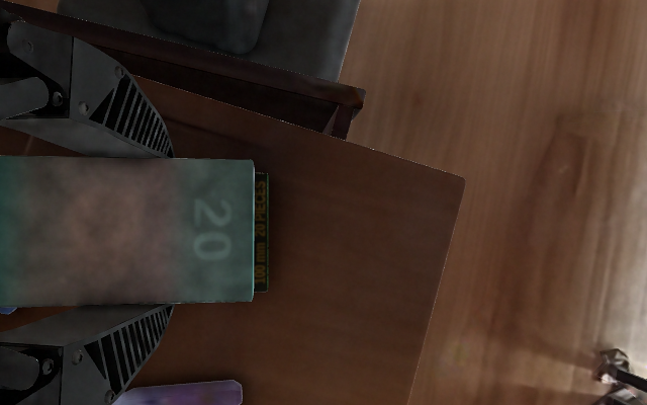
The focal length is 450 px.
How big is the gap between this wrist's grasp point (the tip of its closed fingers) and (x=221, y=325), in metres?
0.07

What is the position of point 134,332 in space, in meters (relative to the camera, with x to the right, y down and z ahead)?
(-0.061, 0.042, 0.147)

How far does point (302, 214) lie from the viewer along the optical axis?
233 millimetres

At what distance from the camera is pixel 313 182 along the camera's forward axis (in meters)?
0.23

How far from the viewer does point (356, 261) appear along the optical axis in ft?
0.77

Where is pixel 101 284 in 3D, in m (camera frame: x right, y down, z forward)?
(-0.079, 0.029, 0.160)

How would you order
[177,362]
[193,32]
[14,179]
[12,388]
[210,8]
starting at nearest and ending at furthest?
[12,388]
[14,179]
[177,362]
[210,8]
[193,32]

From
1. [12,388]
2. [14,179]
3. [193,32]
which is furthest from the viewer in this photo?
[193,32]

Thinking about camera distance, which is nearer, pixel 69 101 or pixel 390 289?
pixel 69 101

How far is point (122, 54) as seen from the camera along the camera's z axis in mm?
259

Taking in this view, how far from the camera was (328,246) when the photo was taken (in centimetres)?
23.4

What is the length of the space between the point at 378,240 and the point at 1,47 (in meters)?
0.18

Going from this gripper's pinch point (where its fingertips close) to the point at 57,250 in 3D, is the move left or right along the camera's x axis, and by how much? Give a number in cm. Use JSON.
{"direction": "left", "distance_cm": 2.4}

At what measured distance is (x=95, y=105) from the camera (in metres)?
0.13

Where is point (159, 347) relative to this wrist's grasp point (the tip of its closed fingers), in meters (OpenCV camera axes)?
(-0.010, 0.059, 0.036)

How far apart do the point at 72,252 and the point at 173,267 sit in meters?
0.04

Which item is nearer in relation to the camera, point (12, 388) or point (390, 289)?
point (12, 388)

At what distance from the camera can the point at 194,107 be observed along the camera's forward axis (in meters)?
0.23

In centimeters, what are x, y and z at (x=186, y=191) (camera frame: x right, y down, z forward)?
(-5.0, -0.4, 16.6)

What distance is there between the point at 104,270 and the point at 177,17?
0.60 metres

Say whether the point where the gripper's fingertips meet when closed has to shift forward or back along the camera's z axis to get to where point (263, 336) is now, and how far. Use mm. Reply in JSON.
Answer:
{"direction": "forward", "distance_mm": 43}

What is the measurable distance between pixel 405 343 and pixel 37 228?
6.92 inches

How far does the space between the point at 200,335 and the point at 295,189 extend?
0.09 meters

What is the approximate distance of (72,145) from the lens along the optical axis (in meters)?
0.15

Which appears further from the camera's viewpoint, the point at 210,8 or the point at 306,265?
the point at 210,8

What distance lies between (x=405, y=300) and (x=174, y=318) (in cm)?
11.8

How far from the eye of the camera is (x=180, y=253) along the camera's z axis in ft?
0.54
